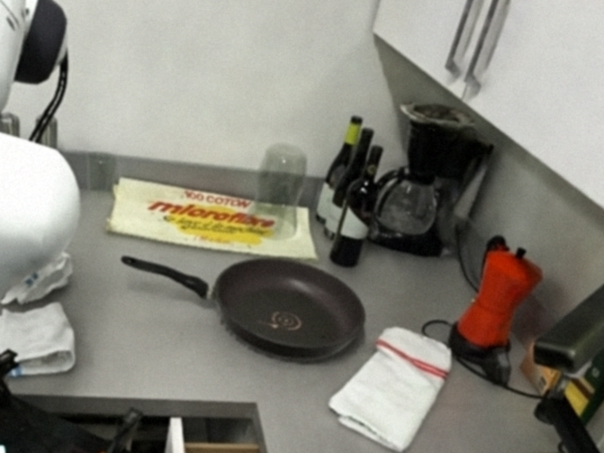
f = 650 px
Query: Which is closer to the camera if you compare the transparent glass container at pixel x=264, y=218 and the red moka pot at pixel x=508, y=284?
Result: the red moka pot
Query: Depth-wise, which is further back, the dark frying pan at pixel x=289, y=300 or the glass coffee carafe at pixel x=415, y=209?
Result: the glass coffee carafe
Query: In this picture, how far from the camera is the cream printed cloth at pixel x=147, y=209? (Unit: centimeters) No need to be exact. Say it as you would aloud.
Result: one hundred sixty-four centimetres
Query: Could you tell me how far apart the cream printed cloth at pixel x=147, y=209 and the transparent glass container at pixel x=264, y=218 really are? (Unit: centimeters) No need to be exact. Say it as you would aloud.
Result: thirty centimetres
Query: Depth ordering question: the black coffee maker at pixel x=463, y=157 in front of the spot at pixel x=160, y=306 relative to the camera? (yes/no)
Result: no
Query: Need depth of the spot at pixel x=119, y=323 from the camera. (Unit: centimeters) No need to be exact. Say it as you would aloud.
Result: one hundred twenty-two centimetres
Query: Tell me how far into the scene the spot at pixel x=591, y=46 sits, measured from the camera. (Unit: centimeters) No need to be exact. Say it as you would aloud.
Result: ninety-two centimetres
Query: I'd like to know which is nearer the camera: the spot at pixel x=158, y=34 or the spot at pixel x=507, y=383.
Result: the spot at pixel x=507, y=383
